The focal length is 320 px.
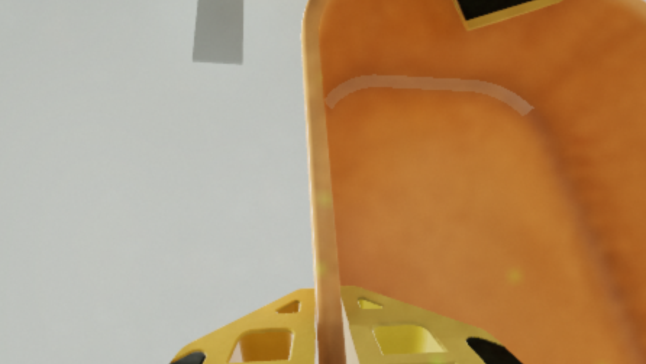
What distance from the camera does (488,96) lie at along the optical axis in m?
0.190

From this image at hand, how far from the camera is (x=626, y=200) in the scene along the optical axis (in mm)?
154

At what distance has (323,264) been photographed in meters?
0.073

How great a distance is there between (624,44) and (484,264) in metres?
0.119

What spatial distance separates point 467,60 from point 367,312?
15.6 cm

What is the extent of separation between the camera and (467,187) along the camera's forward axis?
165 millimetres

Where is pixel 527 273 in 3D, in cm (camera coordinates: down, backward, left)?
(4.0, -15.5, -9.3)

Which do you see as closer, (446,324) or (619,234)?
(446,324)

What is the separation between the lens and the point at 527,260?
0.515 ft

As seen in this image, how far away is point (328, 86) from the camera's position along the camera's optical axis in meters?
0.160

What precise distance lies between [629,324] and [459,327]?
142 mm

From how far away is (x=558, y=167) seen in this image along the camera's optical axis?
179 millimetres

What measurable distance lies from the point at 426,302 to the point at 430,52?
0.122 metres

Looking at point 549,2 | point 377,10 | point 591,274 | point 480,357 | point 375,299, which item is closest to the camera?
point 480,357

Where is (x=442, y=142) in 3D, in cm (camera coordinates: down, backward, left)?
(-2.2, -17.2, -6.3)

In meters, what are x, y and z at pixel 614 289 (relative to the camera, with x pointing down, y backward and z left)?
(0.047, -0.157, -0.132)

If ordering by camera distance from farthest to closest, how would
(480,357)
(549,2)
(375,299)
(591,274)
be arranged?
(591,274), (549,2), (375,299), (480,357)

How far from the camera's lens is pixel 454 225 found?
6.14 inches

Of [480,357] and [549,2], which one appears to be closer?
[480,357]

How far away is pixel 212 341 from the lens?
0.063 m

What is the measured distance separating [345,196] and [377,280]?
3.8cm

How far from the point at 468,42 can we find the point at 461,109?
3.6 centimetres

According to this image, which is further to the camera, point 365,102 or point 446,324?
point 365,102
